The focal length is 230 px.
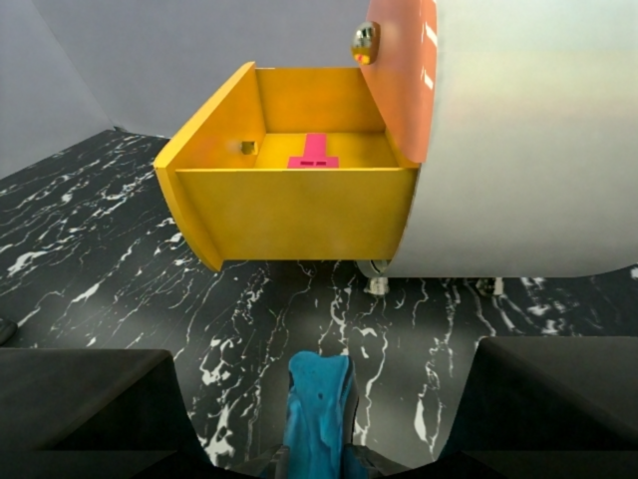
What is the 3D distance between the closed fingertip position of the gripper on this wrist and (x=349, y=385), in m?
0.024

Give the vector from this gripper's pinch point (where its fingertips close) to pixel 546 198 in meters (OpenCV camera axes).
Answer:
(0.116, -0.106, 0.016)

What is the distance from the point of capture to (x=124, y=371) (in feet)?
0.069

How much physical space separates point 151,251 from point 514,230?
38.0cm

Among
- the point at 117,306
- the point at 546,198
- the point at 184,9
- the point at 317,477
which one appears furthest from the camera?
the point at 184,9

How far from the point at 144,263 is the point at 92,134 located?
0.525 m

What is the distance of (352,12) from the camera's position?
325mm

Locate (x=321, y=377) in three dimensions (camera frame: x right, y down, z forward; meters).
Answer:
(0.001, 0.065, 0.109)

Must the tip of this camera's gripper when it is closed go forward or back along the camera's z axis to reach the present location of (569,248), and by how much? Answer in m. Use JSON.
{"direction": "forward", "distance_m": 0.039}

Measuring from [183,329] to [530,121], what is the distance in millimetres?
308

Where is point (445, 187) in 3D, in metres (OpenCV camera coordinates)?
(0.062, -0.026, 0.115)

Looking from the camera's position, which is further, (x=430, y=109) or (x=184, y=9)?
(x=184, y=9)

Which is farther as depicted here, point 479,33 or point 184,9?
point 184,9

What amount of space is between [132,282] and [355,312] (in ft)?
0.875

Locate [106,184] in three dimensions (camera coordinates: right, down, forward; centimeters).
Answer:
(-38.1, -9.9, 41.6)

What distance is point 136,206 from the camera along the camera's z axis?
374mm

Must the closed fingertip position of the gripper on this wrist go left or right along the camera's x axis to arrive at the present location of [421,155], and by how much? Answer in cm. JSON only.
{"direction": "right", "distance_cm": 4.8}

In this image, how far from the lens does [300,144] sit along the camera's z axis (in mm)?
292

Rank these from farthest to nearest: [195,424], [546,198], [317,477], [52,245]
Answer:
[52,245], [195,424], [546,198], [317,477]

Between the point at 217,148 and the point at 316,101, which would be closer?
the point at 217,148

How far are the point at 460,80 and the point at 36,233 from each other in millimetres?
529

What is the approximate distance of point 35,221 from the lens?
35.3 cm

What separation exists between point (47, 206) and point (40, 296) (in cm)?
20.2

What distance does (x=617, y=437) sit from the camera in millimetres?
15

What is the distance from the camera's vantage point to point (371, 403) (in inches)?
7.76

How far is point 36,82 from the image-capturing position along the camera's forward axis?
47.1 centimetres

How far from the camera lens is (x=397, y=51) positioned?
119mm
